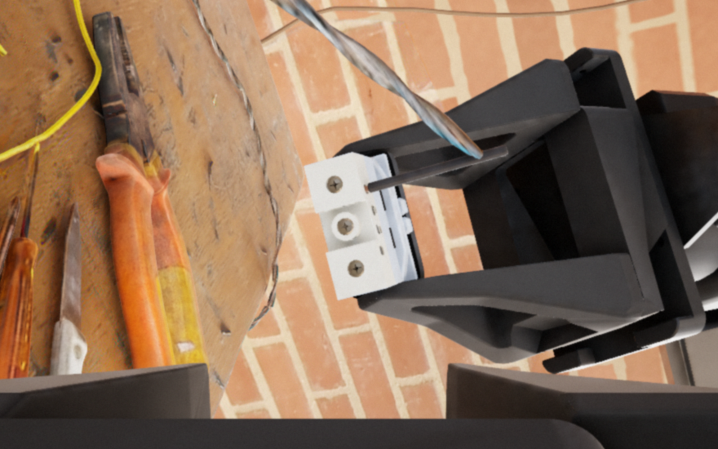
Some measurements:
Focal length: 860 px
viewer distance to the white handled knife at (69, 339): 0.386 meters
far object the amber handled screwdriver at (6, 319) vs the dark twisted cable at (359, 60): the amber handled screwdriver
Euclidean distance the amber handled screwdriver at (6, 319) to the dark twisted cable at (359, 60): 0.210 meters
